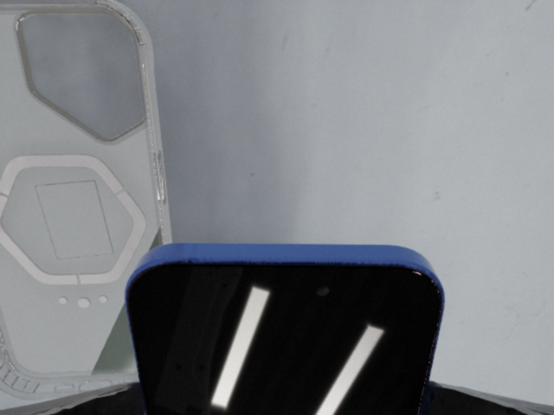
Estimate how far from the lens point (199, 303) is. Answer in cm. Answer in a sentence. The distance between the lens and point (199, 303) is 9.8 centimeters.
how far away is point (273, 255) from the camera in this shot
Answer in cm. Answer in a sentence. Point (273, 255) sits 9.4 centimeters from the camera.
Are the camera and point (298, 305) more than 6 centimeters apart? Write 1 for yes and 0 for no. 1
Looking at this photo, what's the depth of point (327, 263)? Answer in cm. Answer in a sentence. The depth of point (327, 263) is 9.3 centimeters.
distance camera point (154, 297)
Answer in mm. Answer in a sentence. The distance between the lens and point (154, 297) is 97 millimeters.
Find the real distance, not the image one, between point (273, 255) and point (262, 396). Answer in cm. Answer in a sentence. Between point (273, 255) and point (262, 396), the distance is 4.0 centimeters.
